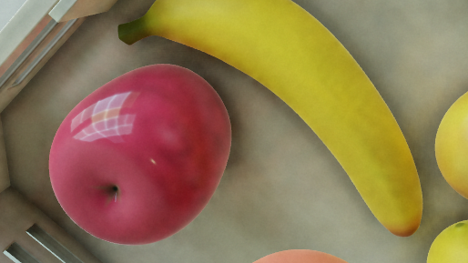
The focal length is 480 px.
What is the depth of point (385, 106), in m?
0.228
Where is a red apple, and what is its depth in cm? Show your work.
Pixel: (148, 125)
Endpoints: (74, 222), (211, 86)
Apparent span = √((211 - 74)² + (222 - 86)²) = 193 px
True span ≈ 8.6 cm
Distance = focal length · true span / apparent span = 480 · 8.6 / 193 = 21.4 cm
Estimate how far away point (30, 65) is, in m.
0.243
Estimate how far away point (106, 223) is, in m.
0.206
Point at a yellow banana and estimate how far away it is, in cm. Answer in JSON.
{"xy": [268, 28], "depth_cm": 20.8}
